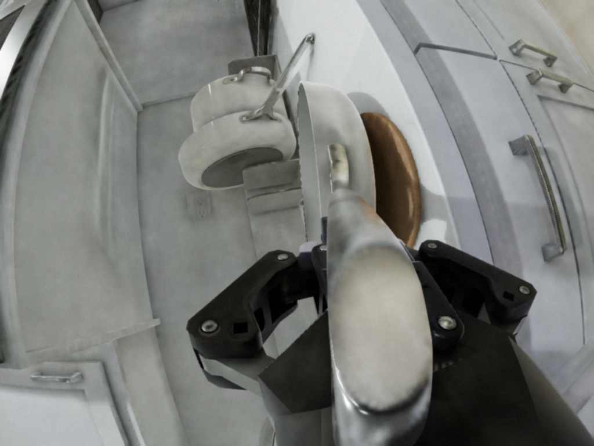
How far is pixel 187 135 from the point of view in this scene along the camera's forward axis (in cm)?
89.8

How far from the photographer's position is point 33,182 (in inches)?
12.73

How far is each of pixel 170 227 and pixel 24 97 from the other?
0.596 meters

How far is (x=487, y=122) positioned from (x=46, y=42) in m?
0.705

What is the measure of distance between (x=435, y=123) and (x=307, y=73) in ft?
1.193

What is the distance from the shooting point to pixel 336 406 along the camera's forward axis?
22 millimetres

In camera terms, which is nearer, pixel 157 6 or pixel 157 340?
pixel 157 340

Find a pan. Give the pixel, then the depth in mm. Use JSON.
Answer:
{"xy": [386, 325], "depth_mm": 26}

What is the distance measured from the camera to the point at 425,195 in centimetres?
24.5

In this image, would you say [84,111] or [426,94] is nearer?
[426,94]

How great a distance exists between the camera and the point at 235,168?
2.183 ft

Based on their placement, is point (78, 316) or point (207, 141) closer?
point (78, 316)

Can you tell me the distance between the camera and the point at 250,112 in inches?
22.46

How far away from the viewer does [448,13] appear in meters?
0.320

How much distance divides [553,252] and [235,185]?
734mm

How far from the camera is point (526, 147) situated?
0.248 meters

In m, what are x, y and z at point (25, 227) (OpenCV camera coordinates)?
(-0.408, 0.007, 0.293)

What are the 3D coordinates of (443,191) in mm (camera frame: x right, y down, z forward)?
(123, -27, 219)
